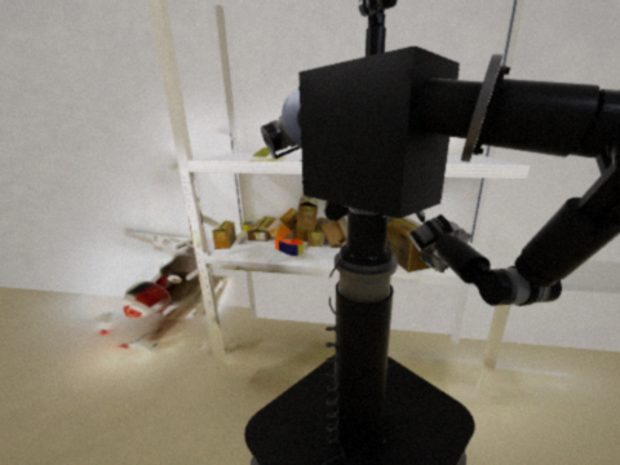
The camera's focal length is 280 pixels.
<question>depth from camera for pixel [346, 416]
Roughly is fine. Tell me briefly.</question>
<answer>Roughly 83 centimetres from the viewpoint.</answer>
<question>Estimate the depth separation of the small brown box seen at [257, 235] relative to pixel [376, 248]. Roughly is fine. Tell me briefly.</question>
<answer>The small brown box seen at [257, 235] is farther by 100 centimetres.</answer>
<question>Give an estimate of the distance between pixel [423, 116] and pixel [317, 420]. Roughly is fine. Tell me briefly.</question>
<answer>99 centimetres or so.</answer>
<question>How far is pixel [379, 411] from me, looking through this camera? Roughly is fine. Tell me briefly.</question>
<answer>About 83 centimetres from the camera.</answer>
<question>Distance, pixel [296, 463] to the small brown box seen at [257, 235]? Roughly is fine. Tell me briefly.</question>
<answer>Best guess: 109 centimetres.</answer>
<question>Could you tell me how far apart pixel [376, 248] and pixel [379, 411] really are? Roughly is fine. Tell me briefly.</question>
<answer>My estimate is 53 centimetres.</answer>
